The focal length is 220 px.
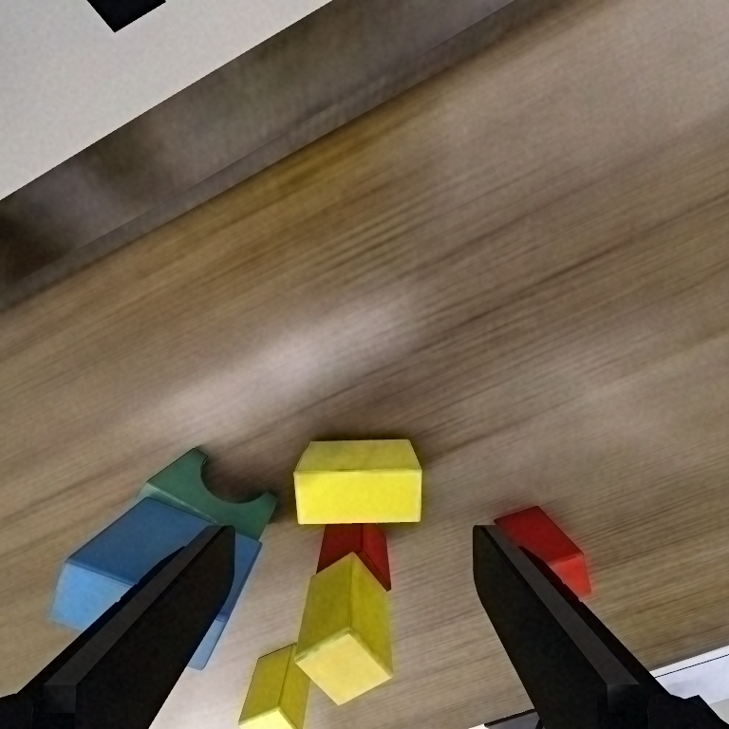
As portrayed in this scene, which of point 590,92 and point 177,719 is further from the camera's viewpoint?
point 177,719

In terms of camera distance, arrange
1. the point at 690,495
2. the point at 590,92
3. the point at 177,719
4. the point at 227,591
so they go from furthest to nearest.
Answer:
the point at 177,719 > the point at 690,495 > the point at 590,92 > the point at 227,591

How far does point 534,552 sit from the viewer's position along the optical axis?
4.60 inches

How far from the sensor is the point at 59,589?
0.250ft

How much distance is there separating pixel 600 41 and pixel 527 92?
36 mm

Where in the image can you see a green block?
(177,483)

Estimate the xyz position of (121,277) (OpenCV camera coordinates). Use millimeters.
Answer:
(-129, -46, 114)

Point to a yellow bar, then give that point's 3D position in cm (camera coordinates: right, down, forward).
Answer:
[364, 493], at (0.0, 6.2, 10.3)

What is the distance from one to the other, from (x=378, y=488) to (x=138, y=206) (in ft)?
0.601

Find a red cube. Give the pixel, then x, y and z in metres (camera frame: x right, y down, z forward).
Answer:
(345, 541), at (-0.010, 0.098, 0.119)

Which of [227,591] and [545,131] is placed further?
[545,131]

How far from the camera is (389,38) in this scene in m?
0.097

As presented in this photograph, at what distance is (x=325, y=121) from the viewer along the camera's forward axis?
0.103 m

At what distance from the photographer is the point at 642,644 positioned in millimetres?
160

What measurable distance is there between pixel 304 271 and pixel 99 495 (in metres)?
0.190

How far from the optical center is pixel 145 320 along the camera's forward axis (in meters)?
0.118

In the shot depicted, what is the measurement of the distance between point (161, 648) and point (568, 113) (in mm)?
233

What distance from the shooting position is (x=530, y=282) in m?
0.116

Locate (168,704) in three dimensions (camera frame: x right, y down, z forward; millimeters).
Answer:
(-153, 265, 168)

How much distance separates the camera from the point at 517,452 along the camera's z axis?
0.435 feet
